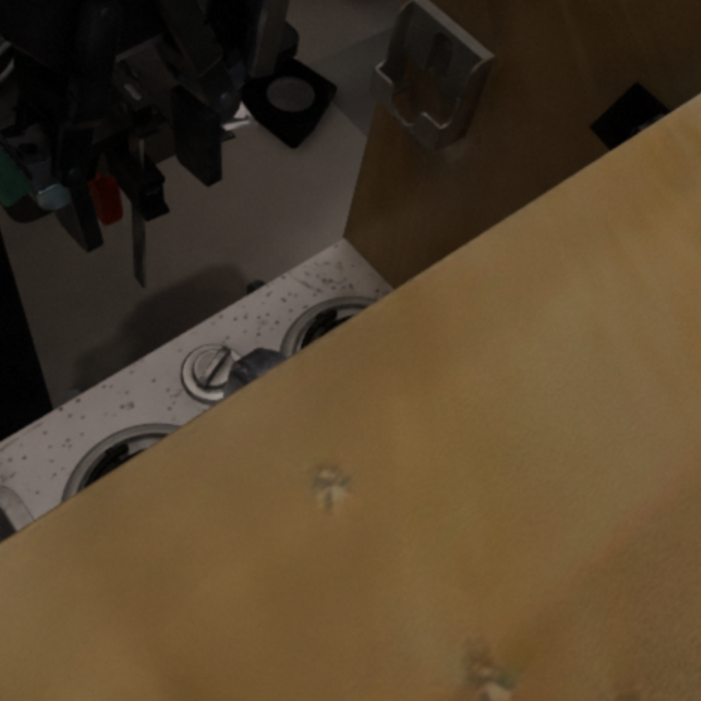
Distance of the stove knob @ (217, 364) from the lens? In inches, please. Roughly is fine.
28 inches

What's the distance to the spot at pixel (324, 367) from the camera position? In inches, please. Roughly is fine.
11 inches

The spot at pixel (294, 559) — depth? In inches, please. Roughly is fine.
10 inches

is the spot at pixel (144, 325) further away than 40 inches from cam
(Y/N)
Y

What's the distance to the spot at pixel (328, 451) from the camera position? In inches, please. Roughly is fine.
10 inches

the depth at the spot at pixel (601, 193)? In inches, please. Roughly is fine.
13 inches

what is distance between the spot at pixel (324, 367) and the spot at pixel (328, 451)
In inches, please. Roughly is fine.
1 inch

I'm wondering how far the spot at pixel (144, 325) is from the stove knob @ (217, 364). In inches, please. Roughly is fine.
27 inches

